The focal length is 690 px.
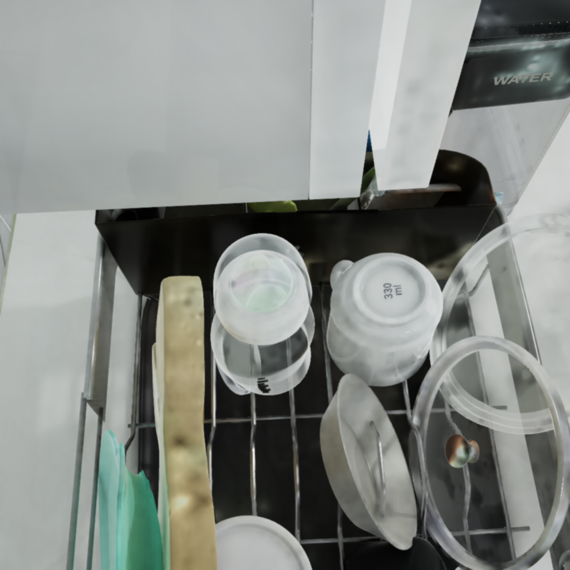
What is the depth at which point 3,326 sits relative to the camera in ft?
2.109

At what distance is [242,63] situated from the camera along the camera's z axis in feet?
0.637

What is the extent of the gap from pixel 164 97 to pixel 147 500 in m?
0.279

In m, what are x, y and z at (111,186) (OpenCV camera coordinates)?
(-0.061, -0.035, 0.243)

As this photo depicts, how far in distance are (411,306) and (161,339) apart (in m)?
0.174

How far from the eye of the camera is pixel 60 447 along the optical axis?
1.934ft

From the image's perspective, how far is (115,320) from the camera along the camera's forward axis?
2.112ft

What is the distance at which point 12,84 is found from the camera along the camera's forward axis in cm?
19.7

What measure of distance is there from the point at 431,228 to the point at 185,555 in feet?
0.982

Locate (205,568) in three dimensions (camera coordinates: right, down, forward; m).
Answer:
(-0.041, 0.144, 0.349)

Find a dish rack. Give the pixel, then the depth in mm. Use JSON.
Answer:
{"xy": [103, 258], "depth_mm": 522}

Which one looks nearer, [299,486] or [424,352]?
[299,486]

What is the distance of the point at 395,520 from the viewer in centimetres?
48.9

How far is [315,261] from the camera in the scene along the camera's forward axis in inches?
22.02

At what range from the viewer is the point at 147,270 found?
0.556 metres

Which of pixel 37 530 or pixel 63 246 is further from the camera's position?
pixel 63 246

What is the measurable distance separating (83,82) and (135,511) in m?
0.278

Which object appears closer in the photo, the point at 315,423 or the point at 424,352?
the point at 424,352

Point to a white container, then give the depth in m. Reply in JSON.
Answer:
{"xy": [387, 306], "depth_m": 0.478}
